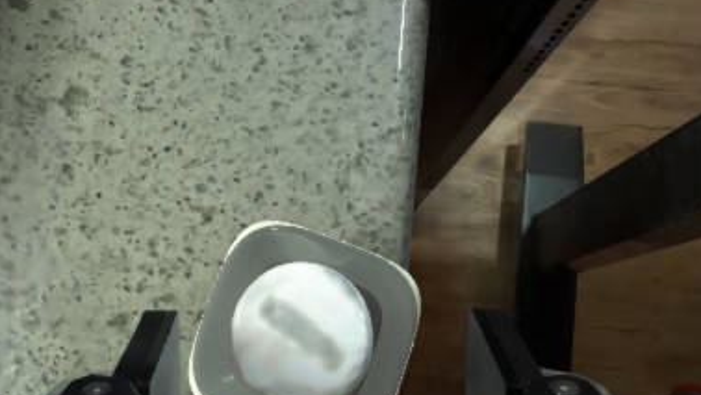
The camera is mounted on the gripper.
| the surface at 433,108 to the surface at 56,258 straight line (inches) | 14.4 |
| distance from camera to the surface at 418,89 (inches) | 16.5 |
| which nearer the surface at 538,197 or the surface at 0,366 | surface at 0,366 |
